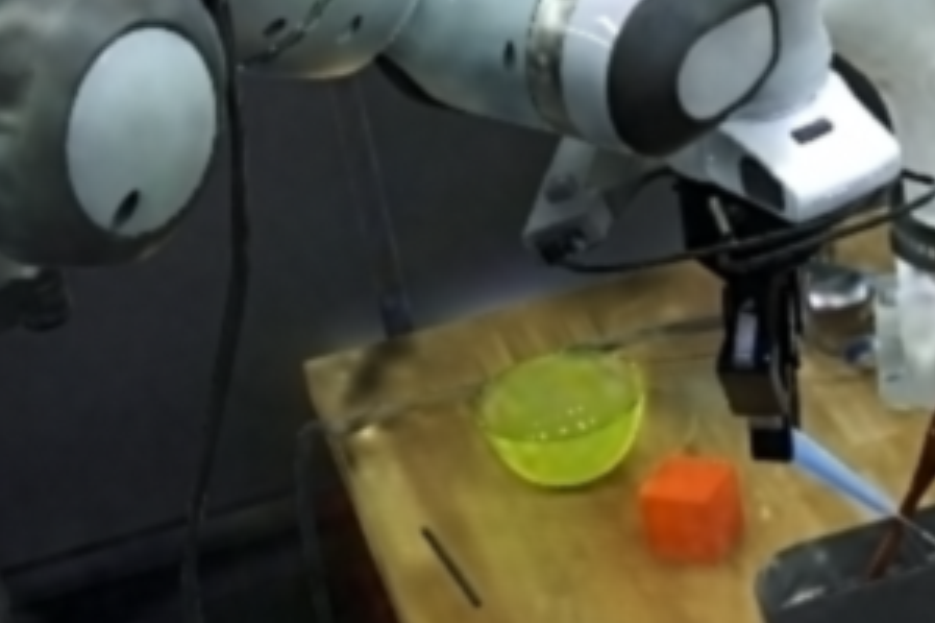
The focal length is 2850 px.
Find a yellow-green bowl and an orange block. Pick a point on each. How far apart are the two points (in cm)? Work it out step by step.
Yellow-green bowl: at (573, 402), depth ≈ 207.0 cm
Orange block: at (683, 514), depth ≈ 188.1 cm
Offset in the image plane ≈ 9.5 cm
Depth offset = 207.0 - 188.1 = 18.9 cm
Straight-line distance = √(offset in the image plane² + depth offset²) = √(9.5² + 18.9²) = 21.2 cm
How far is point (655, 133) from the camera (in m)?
1.272
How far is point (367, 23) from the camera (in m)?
1.095
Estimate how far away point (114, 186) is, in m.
0.926
